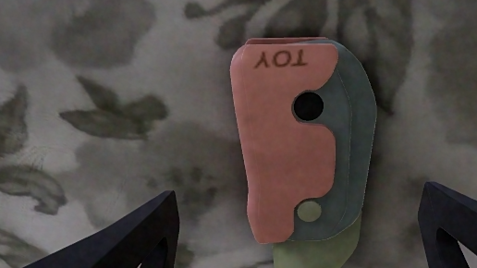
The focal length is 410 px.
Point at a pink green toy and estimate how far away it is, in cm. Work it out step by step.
Position in the image: (299, 135)
Edges: (246, 172), (370, 157)
Apparent size = √((370 - 246)² + (172 - 157)²) = 125 px
Actual size ≈ 4.4 cm
Distance = focal length · actual size / apparent size = 410 · 4.4 / 125 = 14.4 cm
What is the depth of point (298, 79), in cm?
12.6
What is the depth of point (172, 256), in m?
0.121
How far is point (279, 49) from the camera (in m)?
0.122
